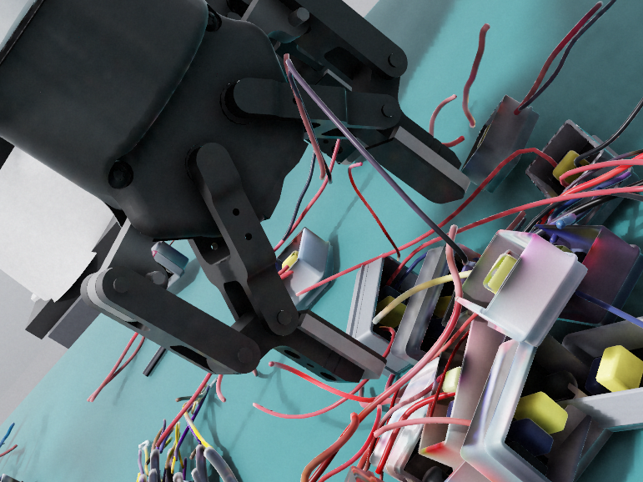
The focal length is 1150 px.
Input: Which has the larger depth value, the open module near (573, 156) or point (85, 31)?
A. point (85, 31) B. the open module near (573, 156)
Output: B
Input: What distance separates point (504, 207) from point (82, 109)?
A. 0.10 m B. 0.29 m C. 0.14 m D. 0.20 m
Output: D
Input: Under 0.2 m from the camera, point (227, 369)?
A. No B. Yes
Output: A
